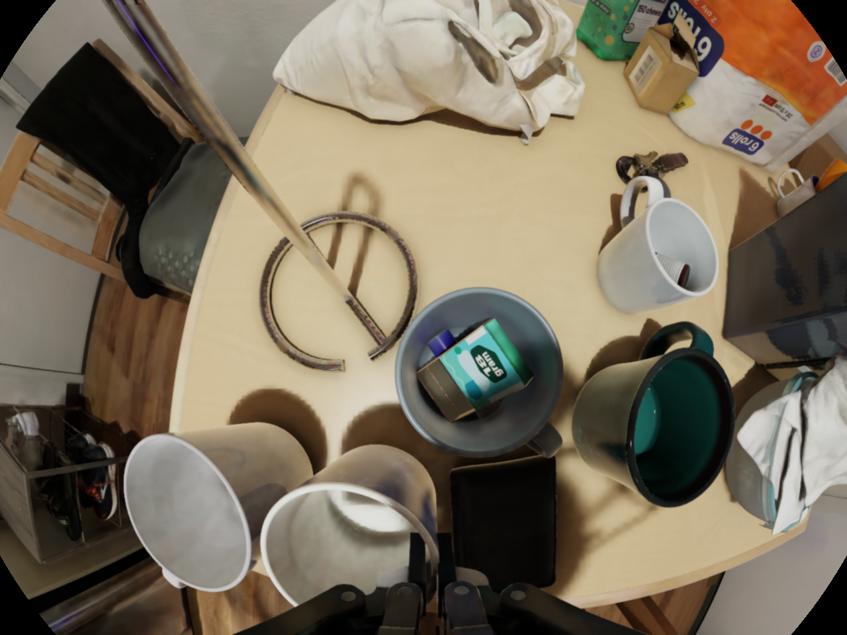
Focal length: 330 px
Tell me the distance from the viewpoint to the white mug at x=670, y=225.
9 inches
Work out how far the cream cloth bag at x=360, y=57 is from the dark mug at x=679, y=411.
16 inches
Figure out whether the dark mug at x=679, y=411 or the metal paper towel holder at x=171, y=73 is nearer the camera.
the metal paper towel holder
